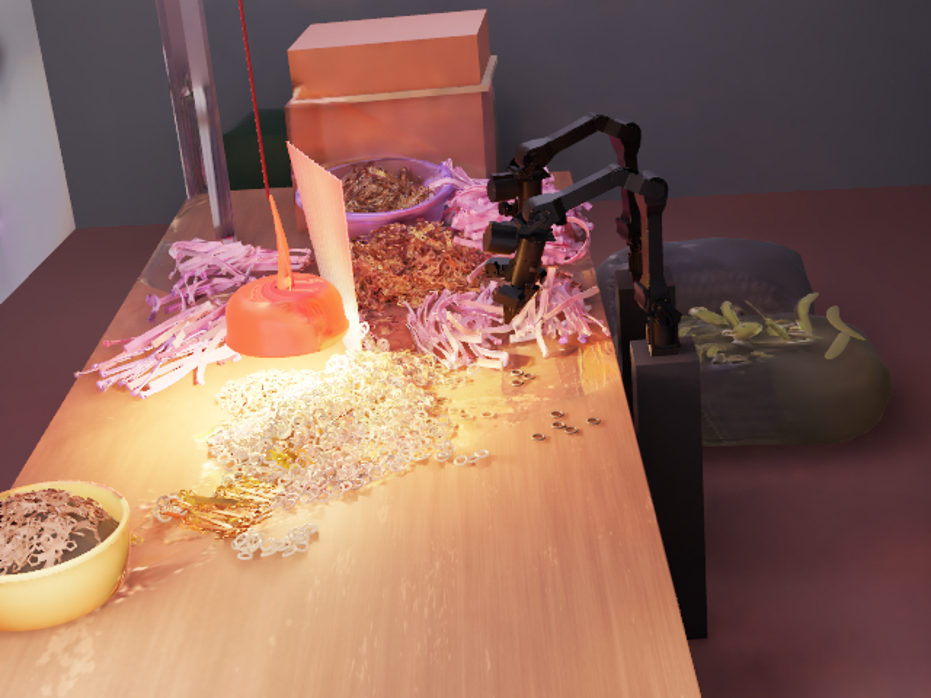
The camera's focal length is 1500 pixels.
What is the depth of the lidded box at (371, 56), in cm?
430.7
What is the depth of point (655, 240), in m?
3.228
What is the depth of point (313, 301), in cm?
309.7
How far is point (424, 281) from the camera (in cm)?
380.2
